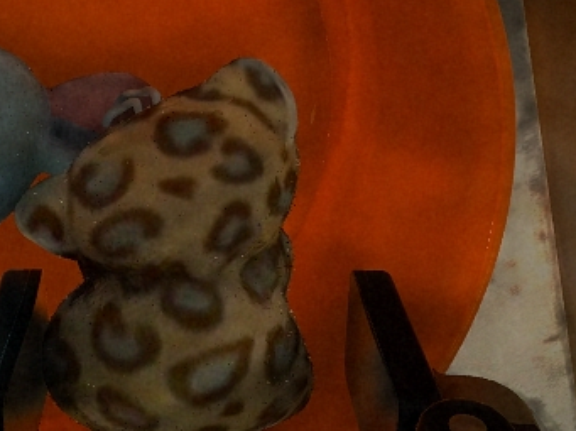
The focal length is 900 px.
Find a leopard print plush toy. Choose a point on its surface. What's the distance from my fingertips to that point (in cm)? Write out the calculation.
Where the fingertips would meet: pixel (198, 302), depth ≈ 16.0 cm
Leopard print plush toy: pixel (166, 250), depth ≈ 13.2 cm
Ahead = object depth − fingertip depth = 13.2 − 16.0 = -2.8 cm
Right of the fingertips ≈ -0.5 cm
Down from the fingertips ≈ -1.4 cm
Distance = √(ahead² + right² + down²) = √((-2.8)² + (-0.5)² + (-1.4)²) = 3.2 cm
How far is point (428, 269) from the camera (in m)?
0.157
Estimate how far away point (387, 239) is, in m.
0.162
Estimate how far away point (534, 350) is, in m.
0.254
